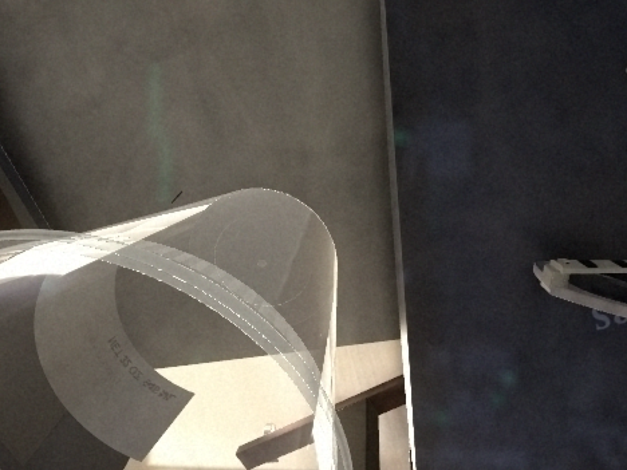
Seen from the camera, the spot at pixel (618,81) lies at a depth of 15.1 centimeters.
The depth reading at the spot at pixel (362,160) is 20.6 centimeters.
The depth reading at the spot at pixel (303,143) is 20.8 centimeters.
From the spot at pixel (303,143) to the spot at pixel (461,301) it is 11.0 centimeters.
